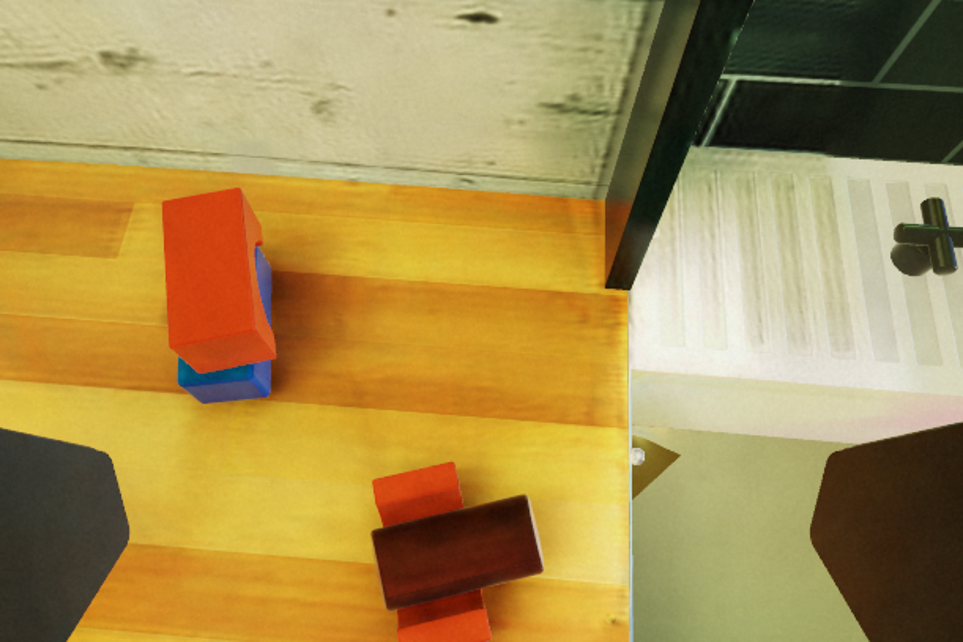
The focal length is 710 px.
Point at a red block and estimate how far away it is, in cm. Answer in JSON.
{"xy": [207, 231], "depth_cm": 26.0}
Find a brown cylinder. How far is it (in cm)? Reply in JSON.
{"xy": [484, 537], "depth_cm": 23.7}
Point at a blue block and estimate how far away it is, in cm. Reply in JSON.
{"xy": [205, 391], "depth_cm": 27.9}
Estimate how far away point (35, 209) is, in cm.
33.3
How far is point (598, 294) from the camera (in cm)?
31.5
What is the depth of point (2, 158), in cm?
34.4
